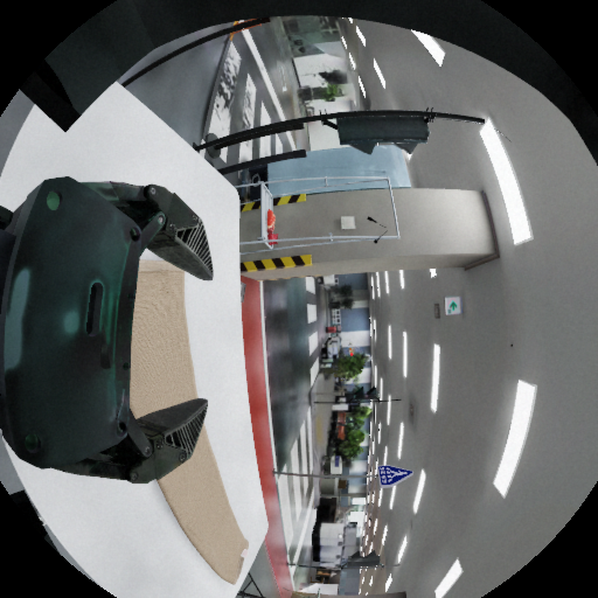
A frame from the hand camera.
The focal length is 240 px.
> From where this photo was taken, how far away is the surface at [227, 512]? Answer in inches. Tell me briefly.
The camera is separated from the surface at [227, 512] by 16 inches.
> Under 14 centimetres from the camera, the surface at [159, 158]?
no
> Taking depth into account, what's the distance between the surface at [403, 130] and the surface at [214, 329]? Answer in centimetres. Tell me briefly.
The distance of the surface at [403, 130] from the surface at [214, 329] is about 184 centimetres.
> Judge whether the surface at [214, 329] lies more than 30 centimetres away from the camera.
yes
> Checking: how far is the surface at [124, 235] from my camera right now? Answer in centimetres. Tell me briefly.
The surface at [124, 235] is at a depth of 6 centimetres.
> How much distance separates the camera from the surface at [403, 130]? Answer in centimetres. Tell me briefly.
The camera is separated from the surface at [403, 130] by 136 centimetres.
